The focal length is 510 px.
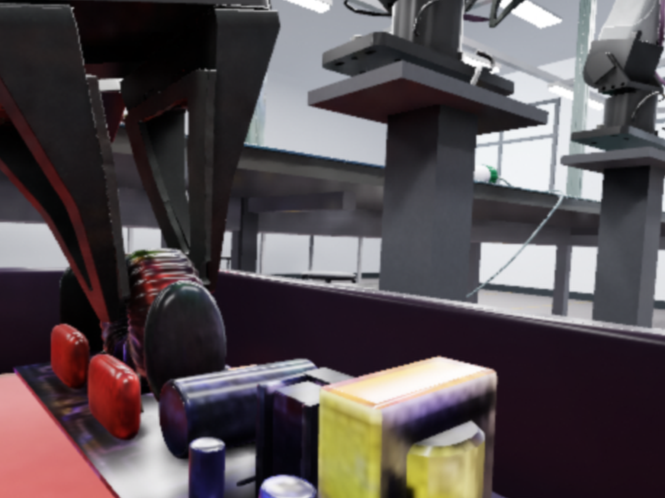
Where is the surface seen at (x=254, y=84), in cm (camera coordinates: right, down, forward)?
(-2.2, -4.5, 14.0)

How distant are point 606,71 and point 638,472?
2.330ft

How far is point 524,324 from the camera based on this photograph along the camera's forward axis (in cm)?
26.0

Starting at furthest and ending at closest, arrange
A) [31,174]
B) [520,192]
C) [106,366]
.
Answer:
[520,192], [31,174], [106,366]

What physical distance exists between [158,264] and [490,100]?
0.384m

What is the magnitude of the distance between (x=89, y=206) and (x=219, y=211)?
39 millimetres

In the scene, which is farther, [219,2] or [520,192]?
[520,192]

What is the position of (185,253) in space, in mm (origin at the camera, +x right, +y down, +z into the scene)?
(-47, 1, 157)

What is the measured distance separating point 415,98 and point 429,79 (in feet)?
0.107

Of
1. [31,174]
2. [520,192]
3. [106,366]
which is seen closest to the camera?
[106,366]

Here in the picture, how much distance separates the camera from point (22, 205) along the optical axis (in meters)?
0.790

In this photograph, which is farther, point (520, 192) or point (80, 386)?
point (520, 192)

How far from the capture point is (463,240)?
0.483 meters

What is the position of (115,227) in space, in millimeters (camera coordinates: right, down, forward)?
(-56, -6, 124)

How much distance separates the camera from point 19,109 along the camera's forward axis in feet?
0.327

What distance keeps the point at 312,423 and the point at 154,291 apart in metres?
0.071

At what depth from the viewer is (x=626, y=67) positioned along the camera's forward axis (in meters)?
0.790

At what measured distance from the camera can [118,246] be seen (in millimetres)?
126

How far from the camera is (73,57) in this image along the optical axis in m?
0.104

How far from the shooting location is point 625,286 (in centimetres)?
78.3

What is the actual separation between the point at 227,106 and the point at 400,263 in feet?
1.162

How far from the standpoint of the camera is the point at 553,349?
9.81 inches
